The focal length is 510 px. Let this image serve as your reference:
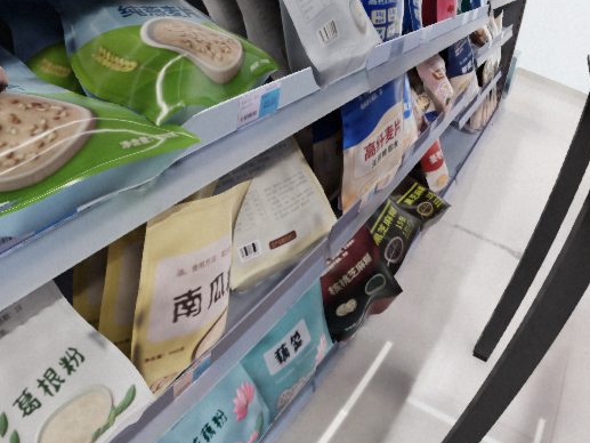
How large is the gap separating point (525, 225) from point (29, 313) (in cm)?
200.2

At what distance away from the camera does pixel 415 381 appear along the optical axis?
125.4 cm

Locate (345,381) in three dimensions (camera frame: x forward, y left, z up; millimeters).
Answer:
(1222, -131, -395)

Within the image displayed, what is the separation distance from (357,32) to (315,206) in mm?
325

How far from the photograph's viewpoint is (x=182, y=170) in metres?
0.416

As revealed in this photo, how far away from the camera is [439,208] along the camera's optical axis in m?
1.620

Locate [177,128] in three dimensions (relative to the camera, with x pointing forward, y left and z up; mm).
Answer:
(379, 89, 72)

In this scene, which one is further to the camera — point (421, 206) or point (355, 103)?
point (421, 206)

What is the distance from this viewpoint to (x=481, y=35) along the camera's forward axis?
1891 millimetres

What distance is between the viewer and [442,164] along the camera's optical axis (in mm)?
1829

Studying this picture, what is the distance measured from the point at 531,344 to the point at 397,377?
2.025ft

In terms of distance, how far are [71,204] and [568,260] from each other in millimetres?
593

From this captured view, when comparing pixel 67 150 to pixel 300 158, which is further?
pixel 300 158

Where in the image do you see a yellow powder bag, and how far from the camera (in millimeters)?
(183, 303), 521 millimeters

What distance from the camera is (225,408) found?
79.7cm

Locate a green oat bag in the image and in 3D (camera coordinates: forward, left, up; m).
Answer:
[156, 73], at (0.386, 0.109, 0.119)

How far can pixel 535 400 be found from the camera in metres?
1.247

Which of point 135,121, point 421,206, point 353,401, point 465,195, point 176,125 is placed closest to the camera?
point 135,121

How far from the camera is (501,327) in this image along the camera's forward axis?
1273 millimetres
